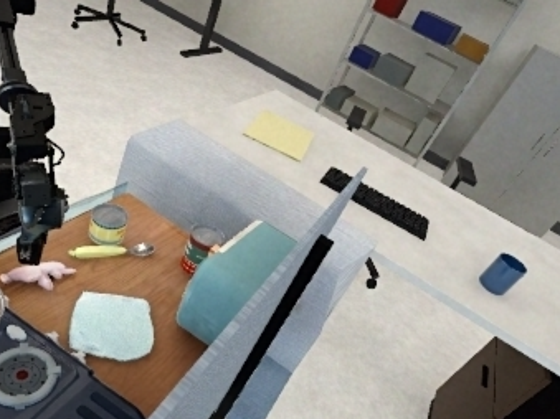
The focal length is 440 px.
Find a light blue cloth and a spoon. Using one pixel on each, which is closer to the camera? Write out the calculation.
Light blue cloth: at (132, 330), depth ≈ 69.8 cm
Spoon: at (141, 248), depth ≈ 85.0 cm
Compare the depths: 69.8 < 85.0
Answer: light blue cloth
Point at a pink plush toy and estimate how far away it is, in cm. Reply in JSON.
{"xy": [25, 274], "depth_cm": 68.7}
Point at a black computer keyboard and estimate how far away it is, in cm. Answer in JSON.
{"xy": [415, 226], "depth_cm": 133.5}
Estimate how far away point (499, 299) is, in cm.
122.3
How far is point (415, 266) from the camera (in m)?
1.198
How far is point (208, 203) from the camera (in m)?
1.002
